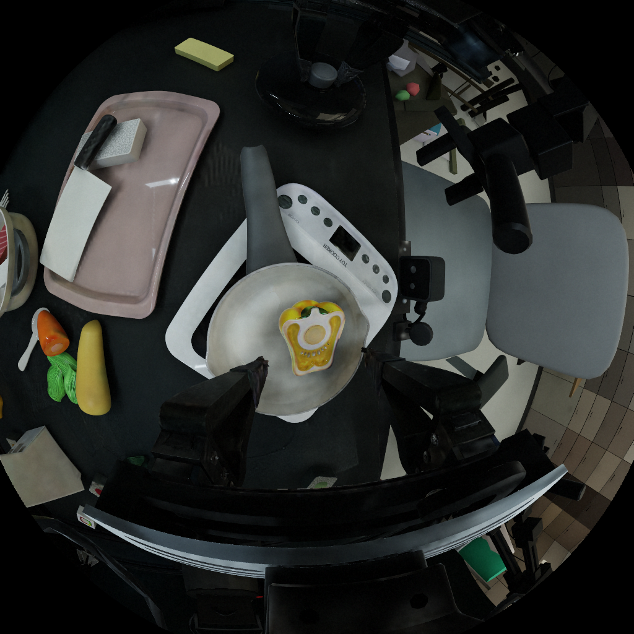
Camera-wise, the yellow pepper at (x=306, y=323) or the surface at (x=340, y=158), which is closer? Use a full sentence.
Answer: From the camera's viewpoint, the closer of the yellow pepper at (x=306, y=323) and the surface at (x=340, y=158) is the yellow pepper at (x=306, y=323).
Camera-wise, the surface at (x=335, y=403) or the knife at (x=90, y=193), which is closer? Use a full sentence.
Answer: From the camera's viewpoint, the closer of the surface at (x=335, y=403) and the knife at (x=90, y=193) is the knife at (x=90, y=193).
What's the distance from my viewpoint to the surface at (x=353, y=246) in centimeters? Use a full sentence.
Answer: The camera sees the surface at (x=353, y=246) at a depth of 20 centimeters.
